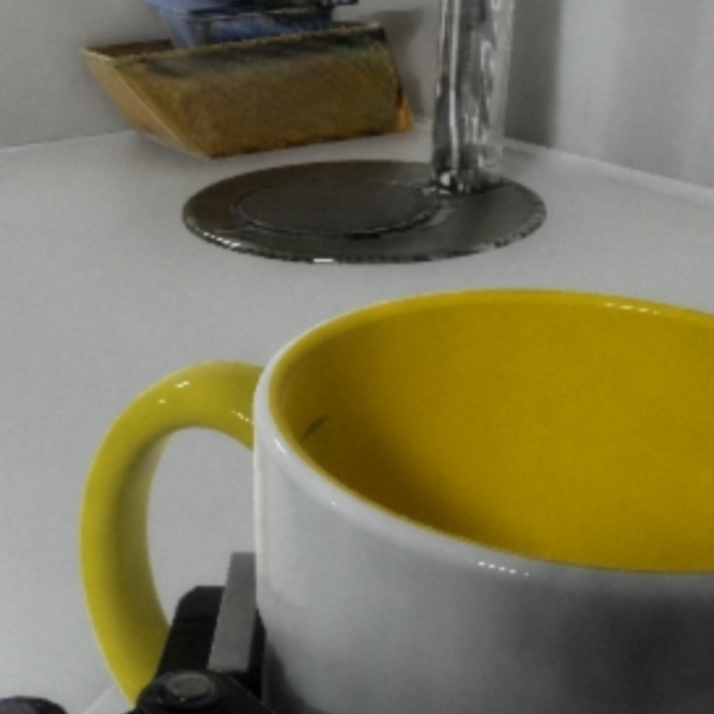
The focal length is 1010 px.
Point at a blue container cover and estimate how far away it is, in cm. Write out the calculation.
Location: (176, 1)
Edge pixels: (147, 2), (357, 2)
Span in the image = 357 - 147 = 210 px
True span ~ 15.2 cm
Distance = focal length * true span / span in the image = 1010 * 15.2 / 210 = 73.1 cm
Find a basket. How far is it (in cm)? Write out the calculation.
Location: (354, 58)
Edge pixels: (115, 106), (399, 78)
Span in the image = sqrt((399 - 115)**2 + (106 - 78)**2) = 285 px
True span ~ 21.8 cm
Distance = focal length * true span / span in the image = 1010 * 21.8 / 285 = 77.3 cm
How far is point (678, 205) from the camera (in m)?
0.61
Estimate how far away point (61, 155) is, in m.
0.76
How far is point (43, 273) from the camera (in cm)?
52.5
